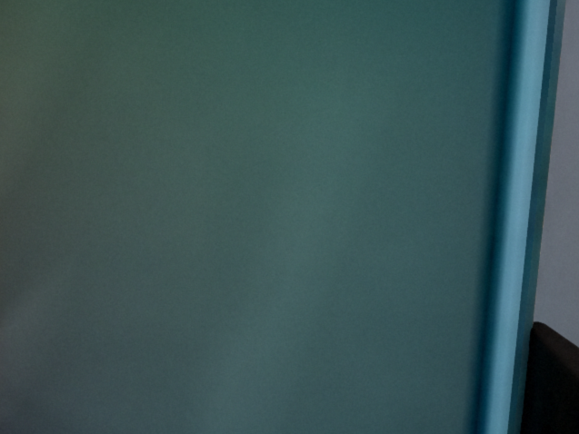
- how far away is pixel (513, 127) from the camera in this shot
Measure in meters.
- 0.104 m
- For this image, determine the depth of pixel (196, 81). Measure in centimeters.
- 10.1 cm
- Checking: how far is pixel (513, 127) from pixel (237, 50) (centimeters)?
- 3.8 cm
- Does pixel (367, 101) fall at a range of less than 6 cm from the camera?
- no
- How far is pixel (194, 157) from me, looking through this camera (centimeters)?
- 10.3 cm
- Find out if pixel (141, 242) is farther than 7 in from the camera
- no
